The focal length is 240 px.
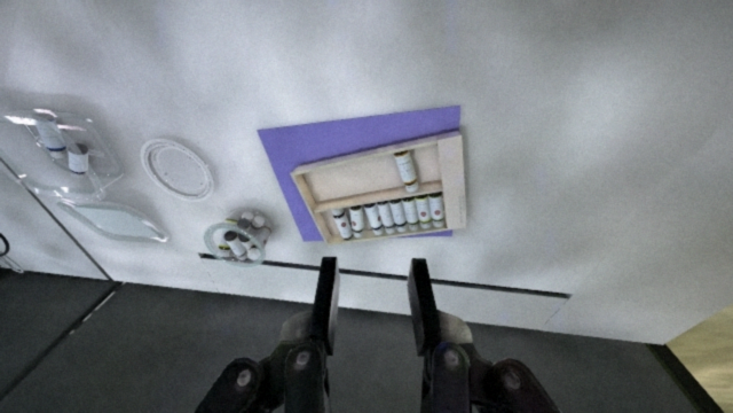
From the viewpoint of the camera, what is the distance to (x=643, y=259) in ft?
1.637

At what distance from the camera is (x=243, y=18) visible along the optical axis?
0.322m

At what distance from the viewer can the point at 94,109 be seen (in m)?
0.419

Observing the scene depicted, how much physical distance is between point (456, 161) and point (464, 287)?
0.366 metres

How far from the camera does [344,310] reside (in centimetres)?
73.7

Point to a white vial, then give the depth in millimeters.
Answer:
(438, 201), 430 millimeters

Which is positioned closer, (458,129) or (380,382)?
(458,129)

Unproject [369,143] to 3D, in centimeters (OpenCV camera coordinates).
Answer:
(0.5, -10.4, 40.6)

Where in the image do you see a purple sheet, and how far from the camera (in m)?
(373, 130), 0.391 m

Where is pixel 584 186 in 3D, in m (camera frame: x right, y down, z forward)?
(0.372, -0.034, 0.416)

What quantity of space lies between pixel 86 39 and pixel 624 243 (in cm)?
97.6

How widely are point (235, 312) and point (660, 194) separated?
987mm

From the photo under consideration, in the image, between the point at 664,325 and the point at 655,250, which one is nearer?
the point at 655,250

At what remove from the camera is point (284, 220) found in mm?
530

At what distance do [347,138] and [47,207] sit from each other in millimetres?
752

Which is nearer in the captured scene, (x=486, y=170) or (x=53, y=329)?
(x=486, y=170)

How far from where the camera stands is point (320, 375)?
3.12 inches

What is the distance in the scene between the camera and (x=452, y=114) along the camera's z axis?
36.5 cm

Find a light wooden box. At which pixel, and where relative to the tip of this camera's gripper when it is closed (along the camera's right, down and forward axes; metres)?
[335, 193], offset (-0.064, -0.056, 0.345)

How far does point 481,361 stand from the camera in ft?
0.285

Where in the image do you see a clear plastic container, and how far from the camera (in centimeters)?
(252,230), 48.2 centimeters
